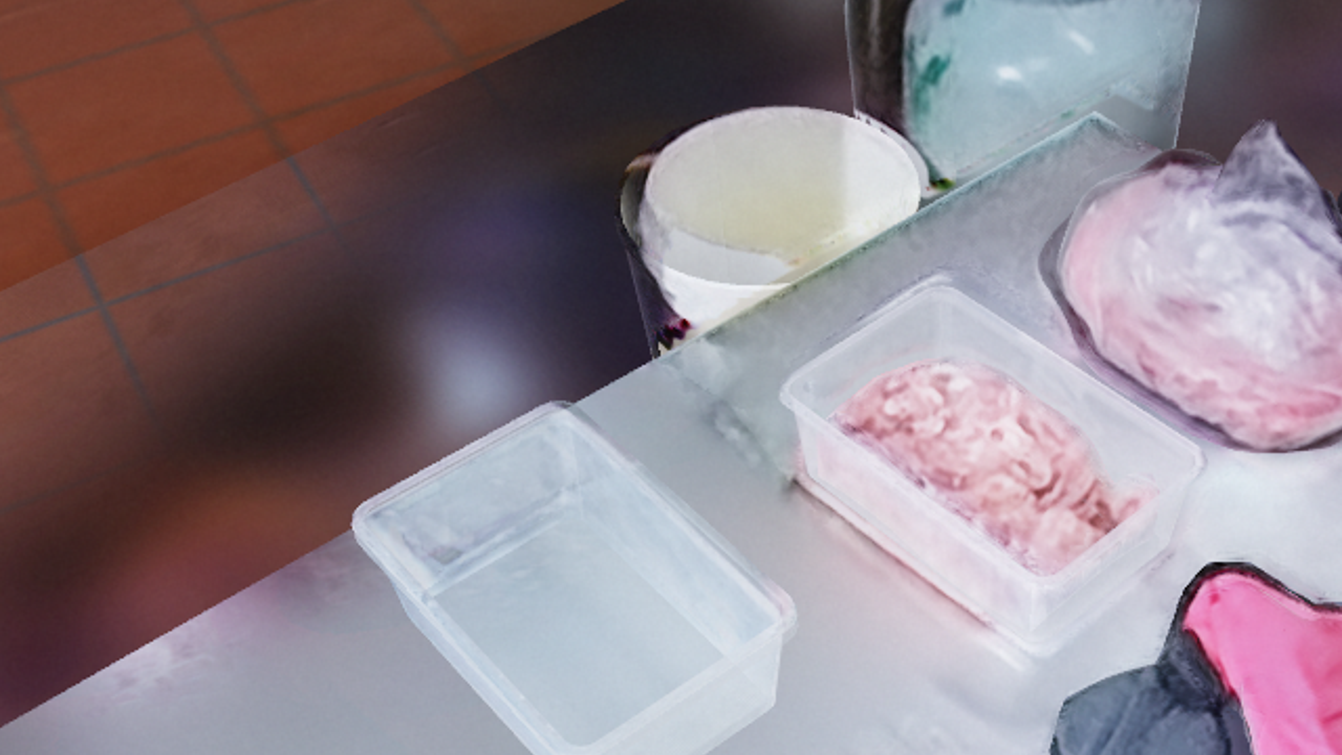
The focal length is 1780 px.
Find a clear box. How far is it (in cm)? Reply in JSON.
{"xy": [984, 581], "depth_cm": 85.4}
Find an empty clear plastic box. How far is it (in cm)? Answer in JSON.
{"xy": [661, 602], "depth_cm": 87.1}
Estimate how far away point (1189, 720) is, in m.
0.80
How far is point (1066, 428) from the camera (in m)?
0.92
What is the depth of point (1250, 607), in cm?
84.8
